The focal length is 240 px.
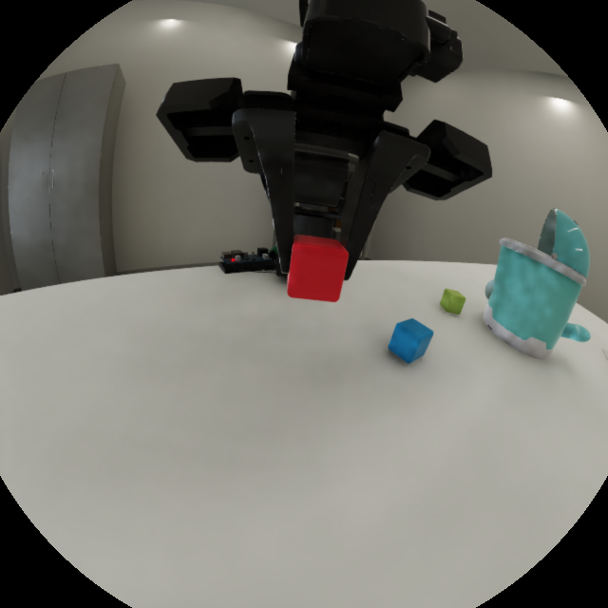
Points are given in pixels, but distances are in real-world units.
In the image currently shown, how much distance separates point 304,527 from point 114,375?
5.48 inches

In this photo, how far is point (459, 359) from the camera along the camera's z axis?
0.190m

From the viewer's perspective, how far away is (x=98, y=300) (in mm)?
188

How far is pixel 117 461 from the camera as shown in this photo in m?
0.071

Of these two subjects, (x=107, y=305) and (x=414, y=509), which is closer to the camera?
(x=414, y=509)

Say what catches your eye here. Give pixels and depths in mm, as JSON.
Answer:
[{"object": "red toy block", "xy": [315, 265], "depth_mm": 103}, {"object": "green toy block", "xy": [452, 300], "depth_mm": 279}, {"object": "blue toy block", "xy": [403, 341], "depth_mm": 178}, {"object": "turquoise bin", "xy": [551, 288], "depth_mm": 170}]

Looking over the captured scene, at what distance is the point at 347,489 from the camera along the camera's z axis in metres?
0.085

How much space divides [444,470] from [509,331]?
0.233 m

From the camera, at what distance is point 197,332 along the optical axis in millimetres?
177

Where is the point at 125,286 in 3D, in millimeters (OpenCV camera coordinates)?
(-207, -20, 226)

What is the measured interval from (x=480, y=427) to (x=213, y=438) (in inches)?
6.55

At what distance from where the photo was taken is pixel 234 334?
0.183 metres

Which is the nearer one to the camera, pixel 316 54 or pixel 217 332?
pixel 316 54

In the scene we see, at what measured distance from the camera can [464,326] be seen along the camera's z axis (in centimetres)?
25.7

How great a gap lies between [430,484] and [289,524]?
0.235ft

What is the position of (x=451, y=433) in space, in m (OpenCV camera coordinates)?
(0.092, 0.081, 0.115)

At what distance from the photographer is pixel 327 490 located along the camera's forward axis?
0.276 ft

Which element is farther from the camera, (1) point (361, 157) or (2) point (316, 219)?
(2) point (316, 219)
